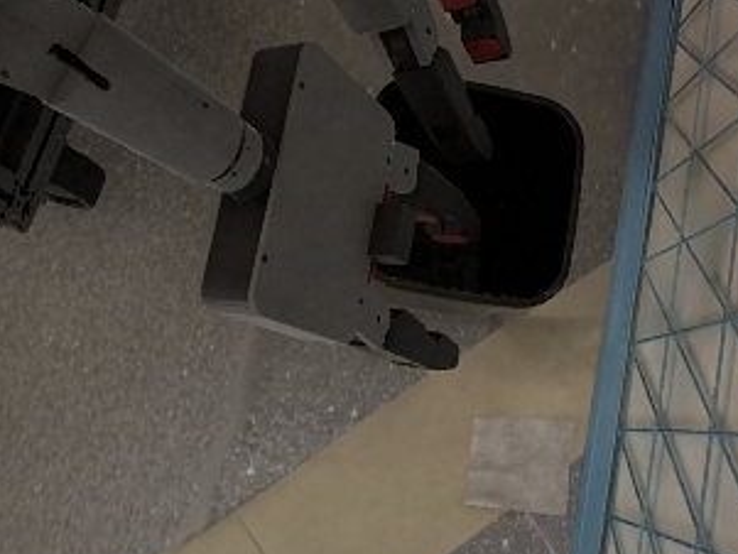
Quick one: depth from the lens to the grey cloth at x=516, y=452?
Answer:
roughly 81.7cm
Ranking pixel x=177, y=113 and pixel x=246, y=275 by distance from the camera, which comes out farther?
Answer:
pixel x=246, y=275
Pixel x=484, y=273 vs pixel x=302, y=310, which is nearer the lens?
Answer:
pixel x=302, y=310
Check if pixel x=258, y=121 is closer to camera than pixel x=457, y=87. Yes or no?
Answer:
yes
